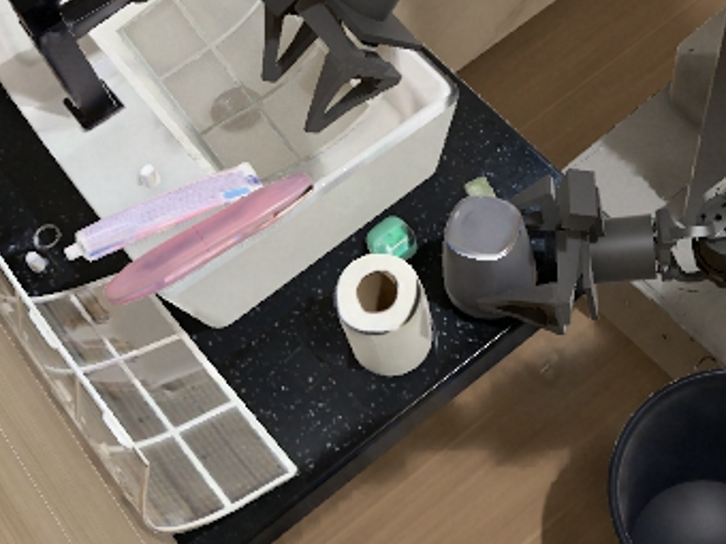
Report the depth value at the pink toothbrush case at 276,197. Give it in inches. -> 34 inches
How far off is the grey container at 472,244 from whoever took this picture? Give it in inches. -> 35 inches
Report the depth value at the spot at pixel 460,451. Give it in inches. -> 68 inches
Report the depth value at the black tap at 86,109. Give it in inches. -> 37 inches
